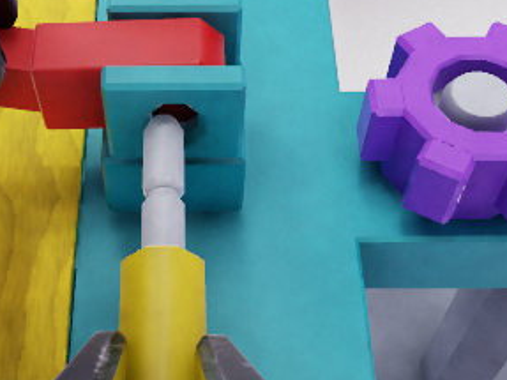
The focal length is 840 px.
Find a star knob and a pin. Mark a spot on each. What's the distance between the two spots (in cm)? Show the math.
Star knob: at (410, 151), depth ~ 18.2 cm
Pin: at (166, 347), depth ~ 13.7 cm
Difference in the image plane ~ 6.5 cm
Depth difference = 18.2 - 13.7 = 4.5 cm
Total distance = sqrt(difference in the image plane**2 + depth difference**2) = sqrt(6.5**2 + 4.5**2) = 7.9 cm
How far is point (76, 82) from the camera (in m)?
0.168
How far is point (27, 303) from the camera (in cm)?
18.0
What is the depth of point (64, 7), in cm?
22.7
